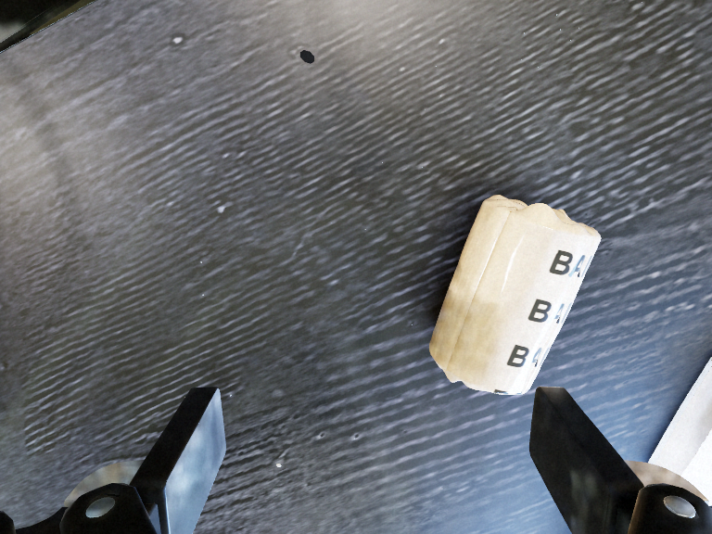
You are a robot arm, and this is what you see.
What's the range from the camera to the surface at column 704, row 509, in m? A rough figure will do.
0.07m
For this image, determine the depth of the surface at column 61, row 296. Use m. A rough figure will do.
0.22m
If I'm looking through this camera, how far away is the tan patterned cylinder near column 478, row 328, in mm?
183mm
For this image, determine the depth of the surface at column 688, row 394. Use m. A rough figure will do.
0.24m
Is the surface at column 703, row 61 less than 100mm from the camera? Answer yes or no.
No
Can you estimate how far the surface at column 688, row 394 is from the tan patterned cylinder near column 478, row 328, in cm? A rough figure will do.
15cm
